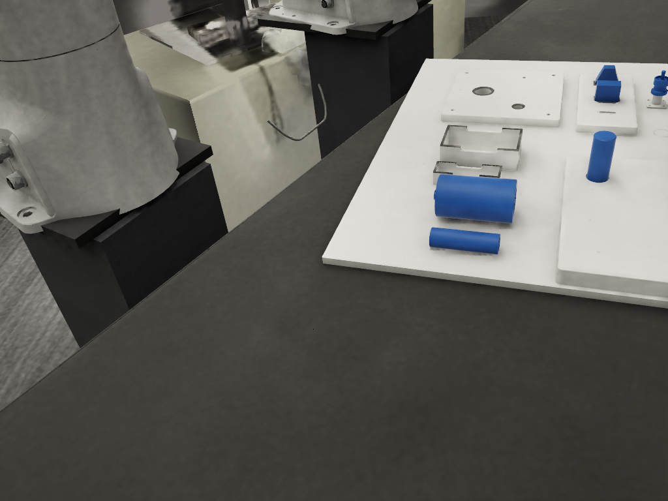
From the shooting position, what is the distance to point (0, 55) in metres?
0.473

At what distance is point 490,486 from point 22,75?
0.441 meters

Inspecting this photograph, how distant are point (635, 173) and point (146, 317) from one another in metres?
0.386

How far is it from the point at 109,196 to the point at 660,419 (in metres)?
0.446

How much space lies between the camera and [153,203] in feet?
1.856

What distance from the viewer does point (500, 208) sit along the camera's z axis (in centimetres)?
45.6

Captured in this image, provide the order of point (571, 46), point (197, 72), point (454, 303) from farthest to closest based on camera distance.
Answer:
point (197, 72) > point (571, 46) > point (454, 303)

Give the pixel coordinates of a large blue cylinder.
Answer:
(484,195)

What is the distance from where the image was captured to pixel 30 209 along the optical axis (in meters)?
0.557

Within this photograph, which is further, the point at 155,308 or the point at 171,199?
the point at 171,199

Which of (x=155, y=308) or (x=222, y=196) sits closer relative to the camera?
(x=155, y=308)

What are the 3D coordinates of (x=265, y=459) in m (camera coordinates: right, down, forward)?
(-0.038, 0.115, 0.341)

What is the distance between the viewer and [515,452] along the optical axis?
1.079 ft

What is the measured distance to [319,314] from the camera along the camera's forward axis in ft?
1.399

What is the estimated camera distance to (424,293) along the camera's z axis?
0.433 meters

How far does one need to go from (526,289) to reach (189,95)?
97.6 cm

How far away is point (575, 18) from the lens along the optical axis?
813mm

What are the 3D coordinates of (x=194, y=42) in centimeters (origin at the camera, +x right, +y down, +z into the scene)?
(-32.8, -49.1, 146.3)
